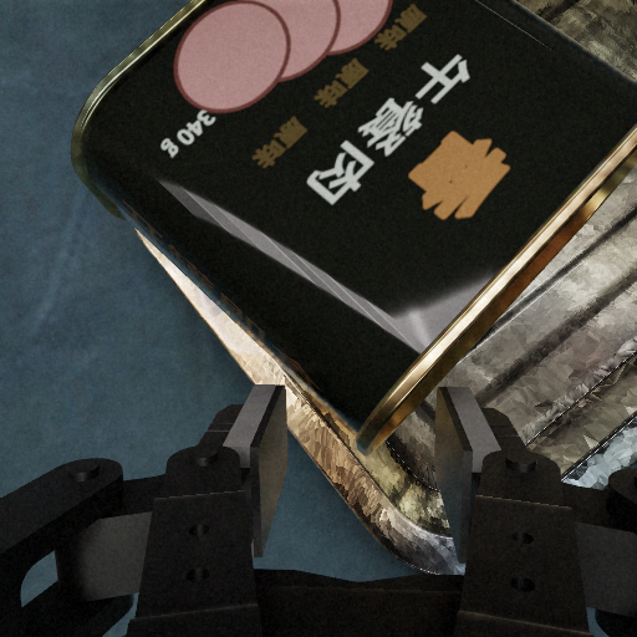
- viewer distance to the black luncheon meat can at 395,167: 13 cm
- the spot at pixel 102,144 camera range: 14 cm
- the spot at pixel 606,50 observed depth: 24 cm
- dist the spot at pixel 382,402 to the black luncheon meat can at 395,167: 5 cm
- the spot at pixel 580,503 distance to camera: 10 cm
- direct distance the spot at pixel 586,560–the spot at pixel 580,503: 1 cm
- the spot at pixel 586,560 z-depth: 10 cm
